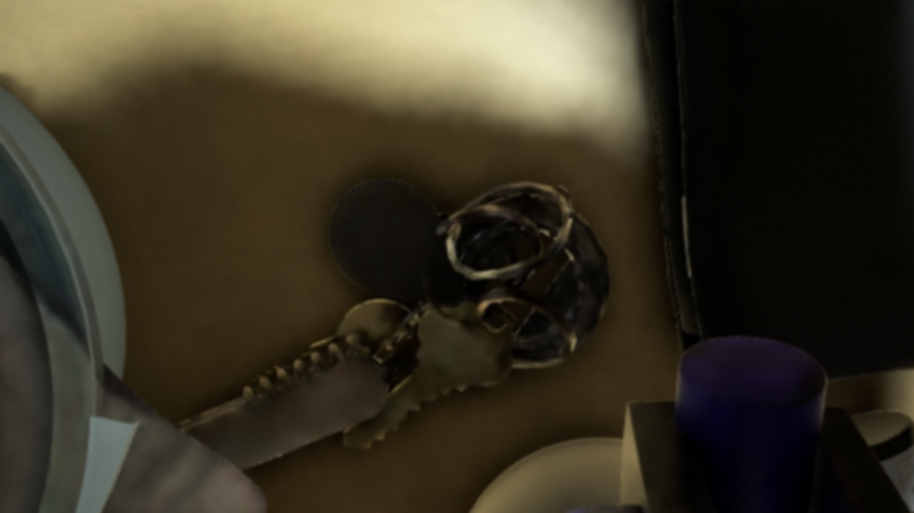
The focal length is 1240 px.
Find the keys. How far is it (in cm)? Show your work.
Pixel: (455, 257)
Edges: (333, 210), (419, 405)
Apparent span = √((419 - 333)² + (405 - 210)²) = 213 px
Actual span ≈ 5.6 cm
Distance from the camera = focal length · actual span / apparent span = 1240 · 5.6 / 213 = 32.6 cm
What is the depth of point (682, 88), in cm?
29.7
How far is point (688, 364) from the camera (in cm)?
15.6
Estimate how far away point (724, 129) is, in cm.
29.5
